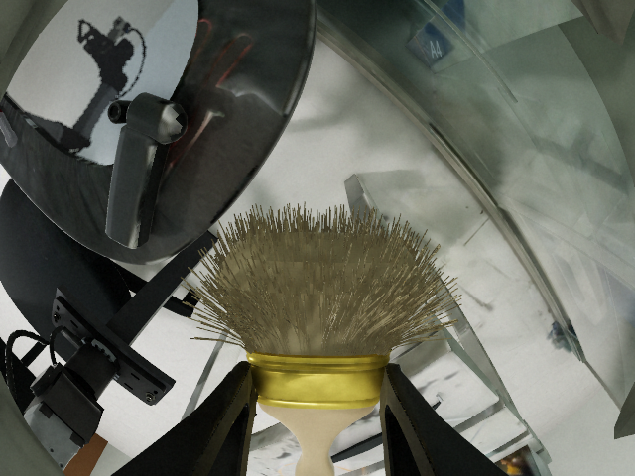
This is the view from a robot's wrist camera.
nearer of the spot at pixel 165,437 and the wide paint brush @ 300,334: spot at pixel 165,437
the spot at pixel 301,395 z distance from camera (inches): 3.6
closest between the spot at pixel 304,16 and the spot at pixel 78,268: spot at pixel 304,16
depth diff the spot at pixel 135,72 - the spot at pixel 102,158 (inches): -1.2
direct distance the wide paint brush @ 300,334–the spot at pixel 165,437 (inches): 1.8
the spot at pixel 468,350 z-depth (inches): 16.6
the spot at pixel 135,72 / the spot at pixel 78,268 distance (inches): 15.6
